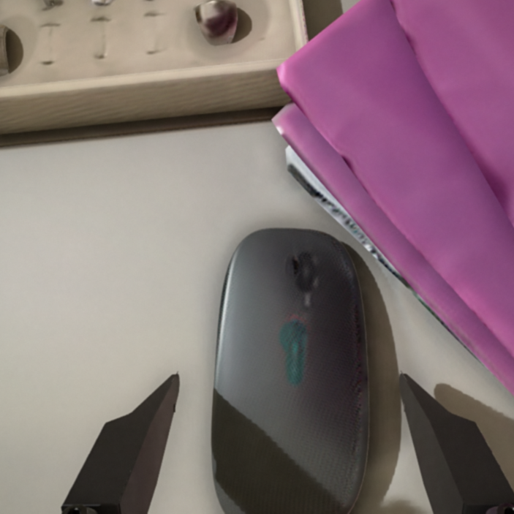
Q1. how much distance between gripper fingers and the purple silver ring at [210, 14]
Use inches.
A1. roughly 5.6 inches

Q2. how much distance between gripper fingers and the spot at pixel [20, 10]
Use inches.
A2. roughly 7.4 inches

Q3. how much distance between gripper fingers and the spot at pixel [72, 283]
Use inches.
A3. roughly 3.8 inches

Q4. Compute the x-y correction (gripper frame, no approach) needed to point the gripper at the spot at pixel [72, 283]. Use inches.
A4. left 3.5 inches, then up 0.8 inches

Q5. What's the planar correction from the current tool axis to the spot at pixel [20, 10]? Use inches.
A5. left 4.5 inches, then up 5.1 inches

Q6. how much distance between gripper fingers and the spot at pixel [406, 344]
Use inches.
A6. roughly 2.1 inches

